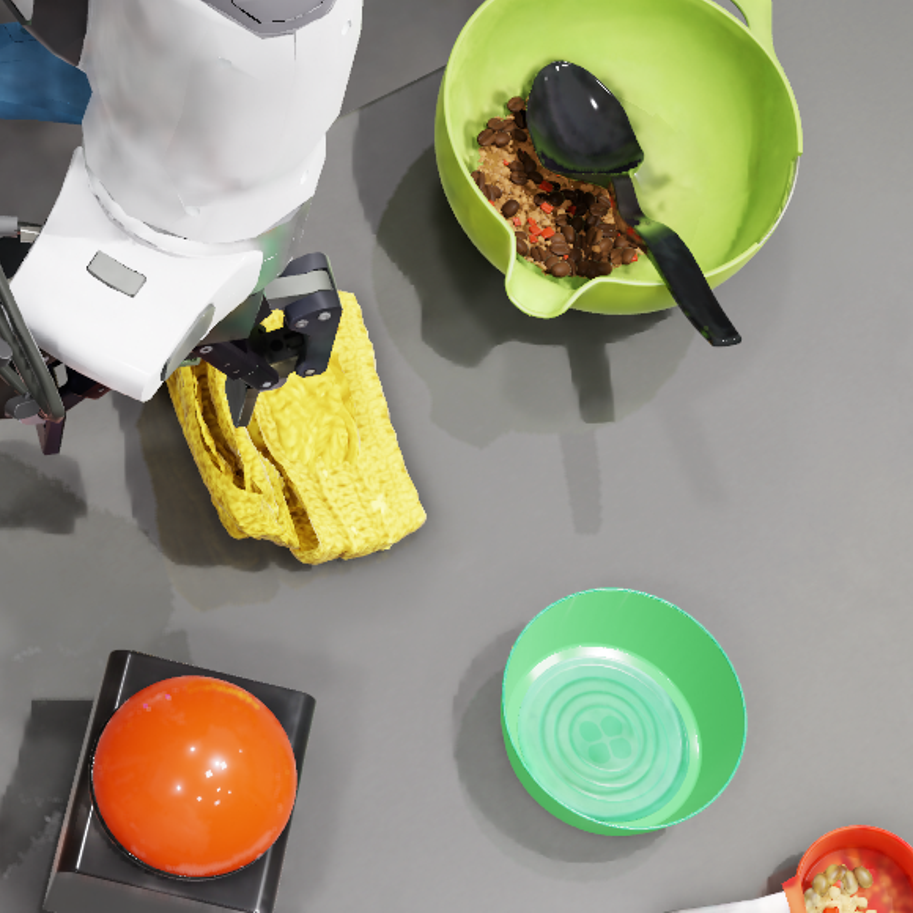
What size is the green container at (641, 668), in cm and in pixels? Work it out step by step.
Physical span ≈ 11.8 cm
Edge pixels: (598, 588), (646, 832)
Apparent span = √((646 - 598)² + (832 - 588)²) = 249 px
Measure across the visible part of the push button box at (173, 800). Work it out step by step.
Physical span ≈ 9.7 cm
Edge pixels: (74, 776), (290, 829)
Apparent span = √((290 - 74)² + (829 - 776)²) = 222 px
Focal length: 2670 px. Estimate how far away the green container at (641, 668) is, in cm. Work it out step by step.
Depth = focal length × physical span / apparent span = 2670 × 11.8 / 249 = 126.5 cm
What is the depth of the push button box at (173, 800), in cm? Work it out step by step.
Depth = focal length × physical span / apparent span = 2670 × 9.7 / 222 = 116.7 cm
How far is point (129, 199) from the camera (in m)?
0.938
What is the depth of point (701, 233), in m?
1.402
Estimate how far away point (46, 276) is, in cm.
95.0
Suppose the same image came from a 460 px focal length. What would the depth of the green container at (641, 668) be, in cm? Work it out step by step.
Depth = focal length × physical span / apparent span = 460 × 11.8 / 249 = 21.8 cm
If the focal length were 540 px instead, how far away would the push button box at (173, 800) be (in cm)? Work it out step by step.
Depth = focal length × physical span / apparent span = 540 × 9.7 / 222 = 23.6 cm
